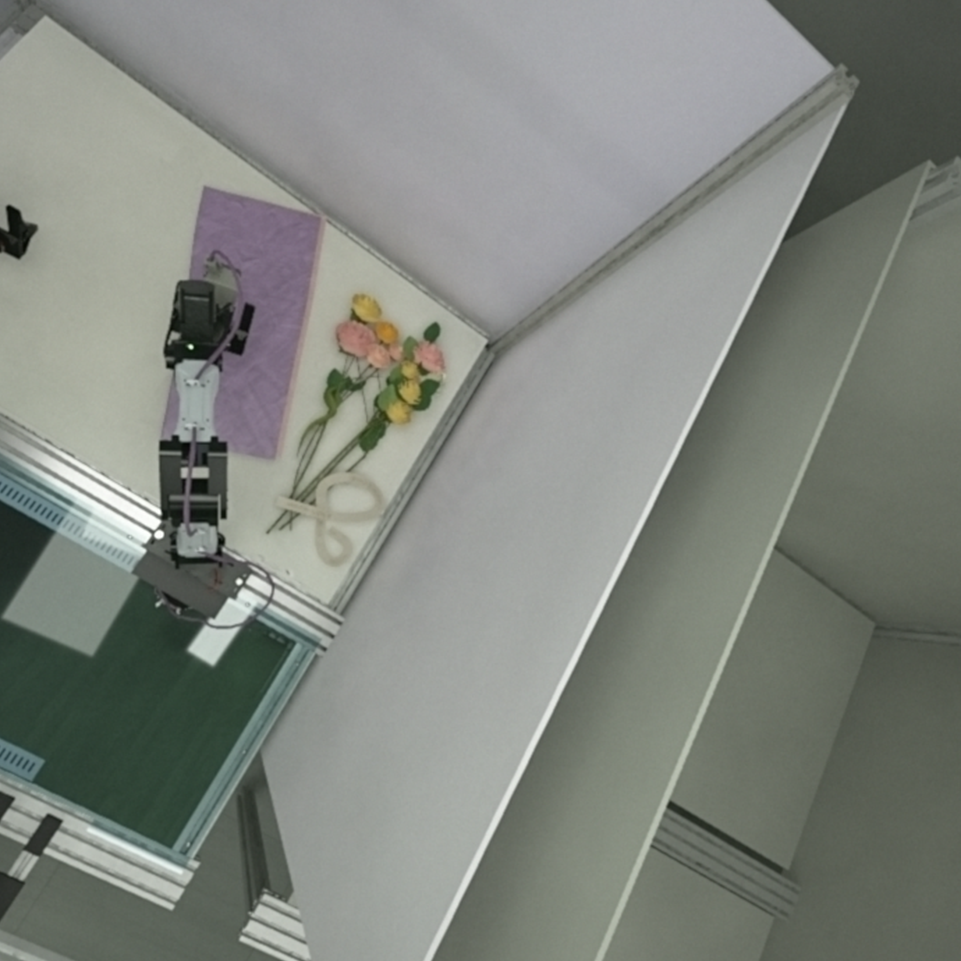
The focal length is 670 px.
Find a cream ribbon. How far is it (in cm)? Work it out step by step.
Position in the image: (333, 532)
Opposite edges: (314, 527), (371, 480)
Size in the image = √((371 − 314)² + (527 − 480)²) = 74 px
Physical size ≈ 15.6 cm
Distance from the camera = focal length × physical size ÷ size in the image = 670 × 15.6 ÷ 74 = 141.2 cm
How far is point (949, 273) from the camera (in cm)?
88.4
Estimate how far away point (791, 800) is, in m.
1.73
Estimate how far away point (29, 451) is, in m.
1.25
